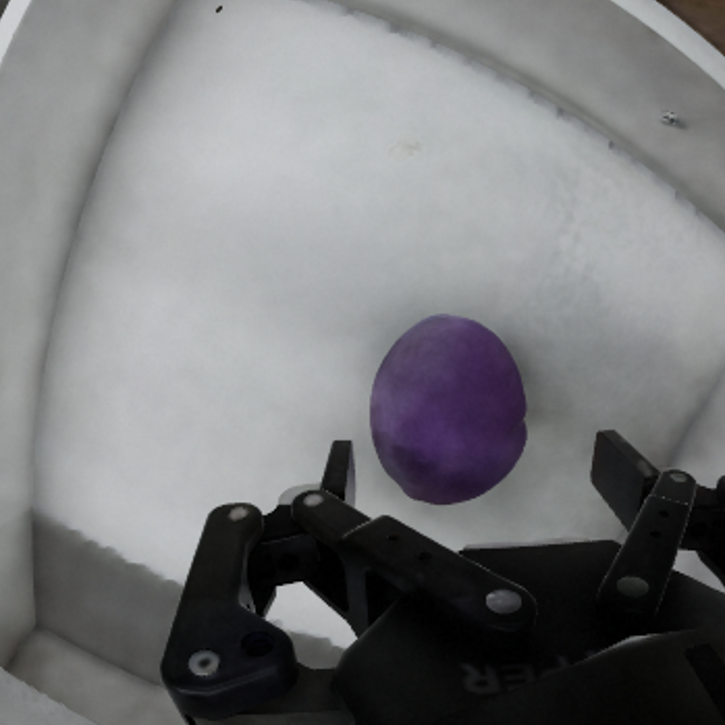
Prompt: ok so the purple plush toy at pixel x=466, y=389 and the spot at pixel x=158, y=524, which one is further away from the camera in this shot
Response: The spot at pixel x=158, y=524

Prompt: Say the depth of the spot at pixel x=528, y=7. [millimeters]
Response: 127mm

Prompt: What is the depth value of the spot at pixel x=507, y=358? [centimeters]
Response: 18cm

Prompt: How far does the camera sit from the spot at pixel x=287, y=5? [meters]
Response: 0.18m

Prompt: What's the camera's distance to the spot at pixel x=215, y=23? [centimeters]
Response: 19cm

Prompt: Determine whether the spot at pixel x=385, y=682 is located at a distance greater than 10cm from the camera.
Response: No

